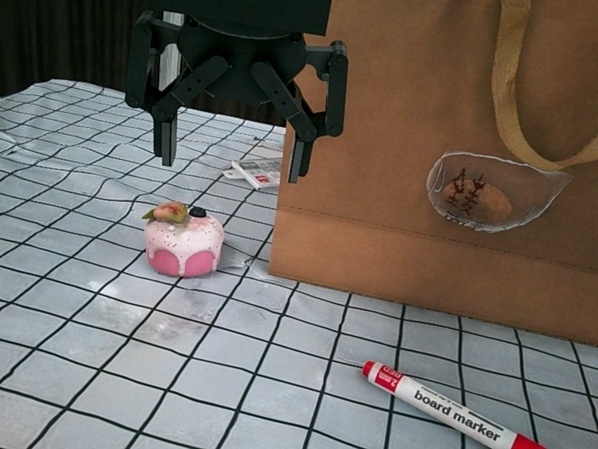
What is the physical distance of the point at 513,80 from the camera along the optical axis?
1.272 ft

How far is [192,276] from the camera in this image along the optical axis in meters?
0.50

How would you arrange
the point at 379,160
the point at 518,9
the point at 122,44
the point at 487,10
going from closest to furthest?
the point at 518,9 < the point at 487,10 < the point at 379,160 < the point at 122,44

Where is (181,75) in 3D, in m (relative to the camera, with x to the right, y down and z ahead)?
(-0.080, -0.102, 0.398)

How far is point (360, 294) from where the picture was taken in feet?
1.68

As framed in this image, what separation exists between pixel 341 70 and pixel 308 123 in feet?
0.14

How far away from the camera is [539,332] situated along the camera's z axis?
19.64 inches

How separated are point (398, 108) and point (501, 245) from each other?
141mm

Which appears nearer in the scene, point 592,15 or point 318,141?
point 592,15

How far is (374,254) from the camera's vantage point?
497mm

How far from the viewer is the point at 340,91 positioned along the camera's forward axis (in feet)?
1.26

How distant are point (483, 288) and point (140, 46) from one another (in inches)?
12.96

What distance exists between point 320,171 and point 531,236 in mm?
177

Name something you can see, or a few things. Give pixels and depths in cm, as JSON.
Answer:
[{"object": "bread", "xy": [487, 182], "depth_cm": 43.8}, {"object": "white packet", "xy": [267, 175], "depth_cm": 71.2}, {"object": "pink cake", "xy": [186, 242], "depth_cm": 48.0}]

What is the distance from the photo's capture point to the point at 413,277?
19.65 inches

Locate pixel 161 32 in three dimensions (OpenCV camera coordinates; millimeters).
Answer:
(-87, -121, 369)

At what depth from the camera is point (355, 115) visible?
0.46 m

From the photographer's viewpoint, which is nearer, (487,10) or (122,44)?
(487,10)
